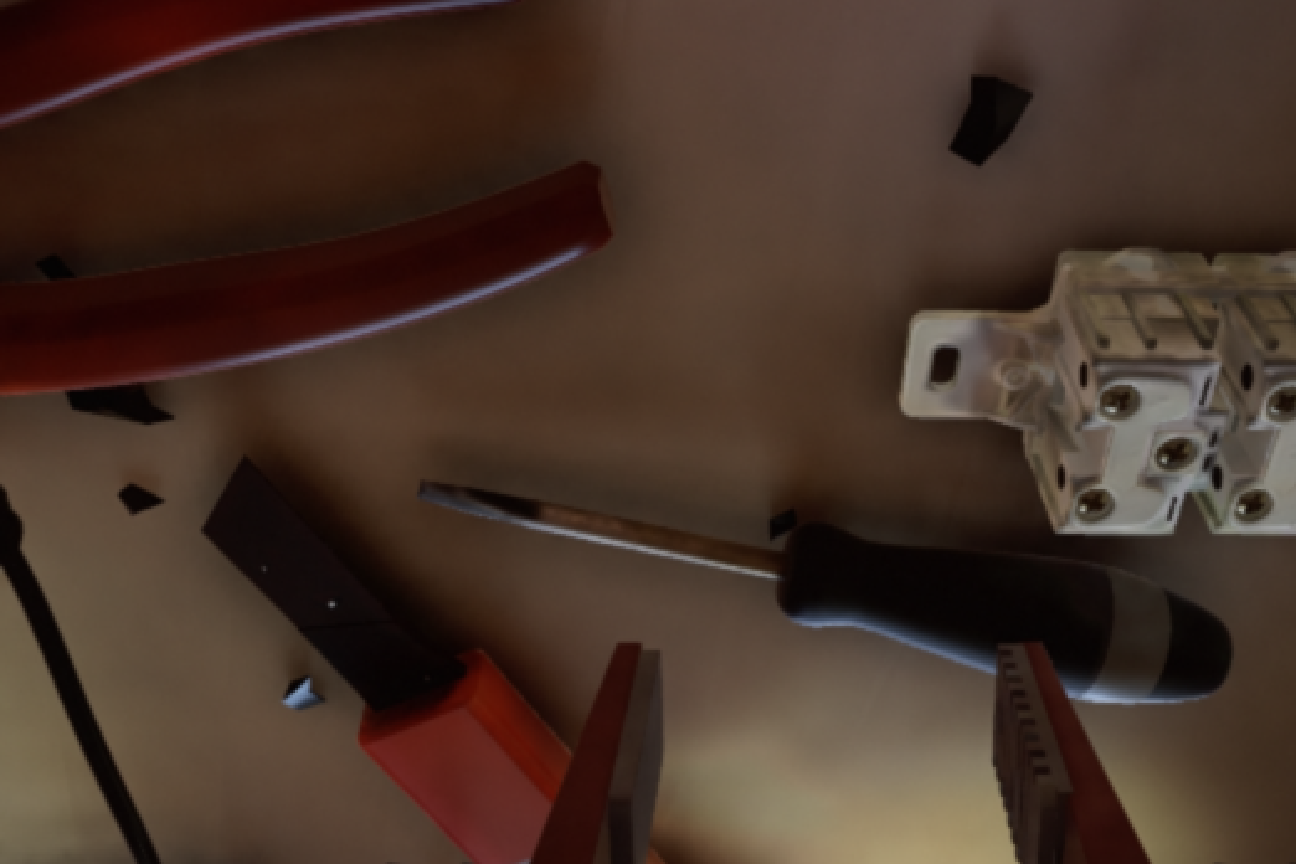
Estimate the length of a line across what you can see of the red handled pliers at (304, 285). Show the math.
Real size ~ 1.6 cm
Endpoints: (296, 246), (318, 349)
Size in pixels = sqrt((318 - 296)**2 + (349 - 246)**2) = 105 px
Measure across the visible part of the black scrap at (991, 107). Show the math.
Real size ~ 1.3 cm
Endpoints: (970, 160), (1004, 79)
Size in pixels = sqrt((1004 - 970)**2 + (160 - 79)**2) = 88 px
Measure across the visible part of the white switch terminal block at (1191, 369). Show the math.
Real size ~ 3.8 cm
Endpoints: (1191, 253), (1191, 491)
Size in pixels = 491 - 253 = 238 px
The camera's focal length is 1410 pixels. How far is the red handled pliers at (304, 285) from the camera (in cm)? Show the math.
Depth = focal length * real size / size in pixels = 1410 * 1.6 / 105 = 21.5 cm
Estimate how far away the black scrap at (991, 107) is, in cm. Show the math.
Depth = focal length * real size / size in pixels = 1410 * 1.3 / 88 = 20.8 cm
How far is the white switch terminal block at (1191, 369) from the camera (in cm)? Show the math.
Depth = focal length * real size / size in pixels = 1410 * 3.8 / 238 = 22.5 cm
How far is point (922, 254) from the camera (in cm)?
22.3
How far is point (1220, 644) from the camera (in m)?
0.252
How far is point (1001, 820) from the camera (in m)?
0.304
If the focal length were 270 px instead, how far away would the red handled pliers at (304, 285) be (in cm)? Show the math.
Depth = focal length * real size / size in pixels = 270 * 1.6 / 105 = 4.1 cm
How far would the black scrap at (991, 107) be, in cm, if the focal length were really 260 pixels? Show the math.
Depth = focal length * real size / size in pixels = 260 * 1.3 / 88 = 3.8 cm
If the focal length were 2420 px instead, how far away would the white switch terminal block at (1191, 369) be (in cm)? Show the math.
Depth = focal length * real size / size in pixels = 2420 * 3.8 / 238 = 38.6 cm
